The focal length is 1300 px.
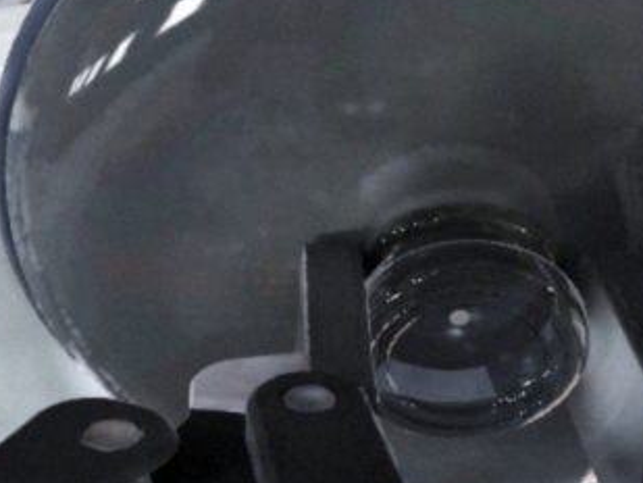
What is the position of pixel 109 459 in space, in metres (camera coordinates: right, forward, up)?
(-0.018, 0.109, -0.018)

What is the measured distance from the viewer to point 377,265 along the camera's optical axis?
0.161 meters

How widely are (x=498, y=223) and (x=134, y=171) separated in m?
0.045

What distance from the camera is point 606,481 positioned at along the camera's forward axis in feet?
0.488

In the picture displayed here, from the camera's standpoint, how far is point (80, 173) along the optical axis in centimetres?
15.8

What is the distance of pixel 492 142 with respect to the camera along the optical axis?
0.153m

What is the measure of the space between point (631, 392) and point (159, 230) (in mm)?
60

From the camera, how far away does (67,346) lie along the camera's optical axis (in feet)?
0.600

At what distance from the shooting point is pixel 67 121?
0.508 feet

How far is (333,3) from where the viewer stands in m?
0.141

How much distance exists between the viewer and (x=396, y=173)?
0.155 m

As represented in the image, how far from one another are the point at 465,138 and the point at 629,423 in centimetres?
3.7

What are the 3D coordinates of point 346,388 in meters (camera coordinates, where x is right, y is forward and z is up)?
(0.002, 0.121, -0.014)

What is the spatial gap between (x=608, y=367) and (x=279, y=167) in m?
0.045

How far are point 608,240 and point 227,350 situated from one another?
0.052 metres

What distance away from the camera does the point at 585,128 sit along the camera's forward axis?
152 millimetres

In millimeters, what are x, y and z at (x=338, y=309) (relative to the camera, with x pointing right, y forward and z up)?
(2, 143, -7)
